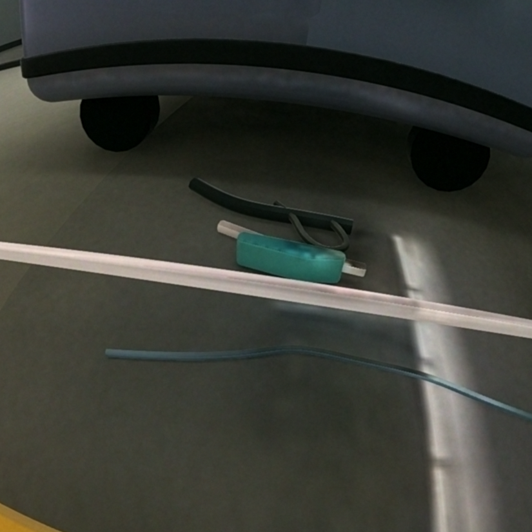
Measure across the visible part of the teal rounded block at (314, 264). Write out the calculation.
Real span ~ 11.2 cm
Edges: (236, 248), (364, 275)
Span in pixels = sqrt((364 - 236)**2 + (275 - 248)**2) = 131 px
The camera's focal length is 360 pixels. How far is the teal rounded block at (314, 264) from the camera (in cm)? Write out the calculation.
Distance = focal length * real span / span in pixels = 360 * 11.2 / 131 = 30.8 cm
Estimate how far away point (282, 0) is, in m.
0.27
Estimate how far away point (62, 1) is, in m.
0.23
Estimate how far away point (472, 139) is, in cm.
38.2
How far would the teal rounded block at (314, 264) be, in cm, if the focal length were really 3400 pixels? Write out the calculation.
Distance = focal length * real span / span in pixels = 3400 * 11.2 / 131 = 290.7 cm
